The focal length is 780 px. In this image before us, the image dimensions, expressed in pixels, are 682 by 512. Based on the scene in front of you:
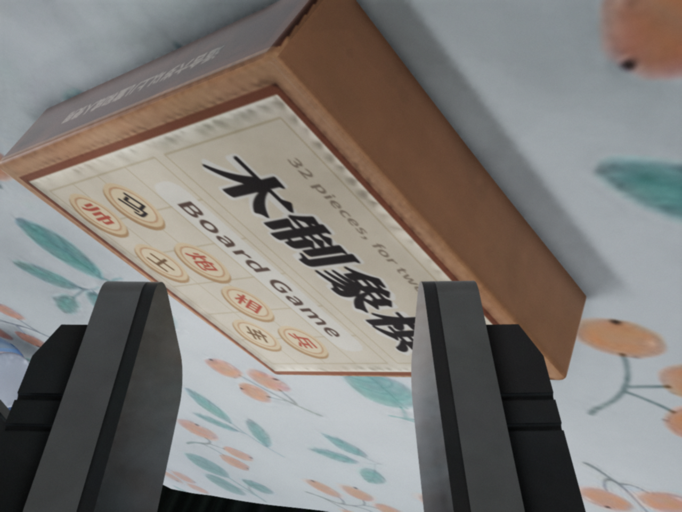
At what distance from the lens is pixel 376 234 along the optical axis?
160 millimetres

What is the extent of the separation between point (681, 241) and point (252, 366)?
0.705 ft

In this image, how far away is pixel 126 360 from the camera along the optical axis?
86 mm

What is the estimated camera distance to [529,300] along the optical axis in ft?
0.574

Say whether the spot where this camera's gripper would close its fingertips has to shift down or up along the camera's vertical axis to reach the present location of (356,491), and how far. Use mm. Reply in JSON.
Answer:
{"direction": "down", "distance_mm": 126}

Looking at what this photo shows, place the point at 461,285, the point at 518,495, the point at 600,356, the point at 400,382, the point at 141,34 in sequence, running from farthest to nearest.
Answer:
the point at 400,382
the point at 600,356
the point at 141,34
the point at 461,285
the point at 518,495

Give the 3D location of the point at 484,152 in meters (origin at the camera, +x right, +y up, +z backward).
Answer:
(0.030, 0.021, -0.161)

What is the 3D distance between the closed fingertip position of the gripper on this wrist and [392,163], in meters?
0.057

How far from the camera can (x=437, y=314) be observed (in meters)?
0.091

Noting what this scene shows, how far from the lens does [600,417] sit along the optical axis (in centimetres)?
25.2

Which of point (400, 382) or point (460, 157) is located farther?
point (400, 382)

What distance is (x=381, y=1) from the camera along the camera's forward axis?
0.451ft

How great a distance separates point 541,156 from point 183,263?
0.101 meters

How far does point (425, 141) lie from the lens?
0.497ft

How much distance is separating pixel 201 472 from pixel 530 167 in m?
0.490

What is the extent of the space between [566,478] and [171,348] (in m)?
0.052

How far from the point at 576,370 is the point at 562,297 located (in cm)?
5.4

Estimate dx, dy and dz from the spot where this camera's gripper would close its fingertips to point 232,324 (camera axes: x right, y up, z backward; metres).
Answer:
(-0.027, -0.007, -0.136)

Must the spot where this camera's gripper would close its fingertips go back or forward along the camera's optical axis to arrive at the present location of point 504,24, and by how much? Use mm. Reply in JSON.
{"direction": "forward", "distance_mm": 32}

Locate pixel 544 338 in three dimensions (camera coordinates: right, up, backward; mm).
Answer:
(46, -19, -178)

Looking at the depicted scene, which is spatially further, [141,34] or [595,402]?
[595,402]

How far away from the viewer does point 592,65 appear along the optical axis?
13.2cm

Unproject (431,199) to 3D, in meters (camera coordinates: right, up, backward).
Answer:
(0.018, 0.011, -0.152)

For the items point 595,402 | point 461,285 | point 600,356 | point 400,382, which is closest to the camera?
point 461,285

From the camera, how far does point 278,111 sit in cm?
13.8

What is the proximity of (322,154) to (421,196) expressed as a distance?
21mm

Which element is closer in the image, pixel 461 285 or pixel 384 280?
pixel 461 285
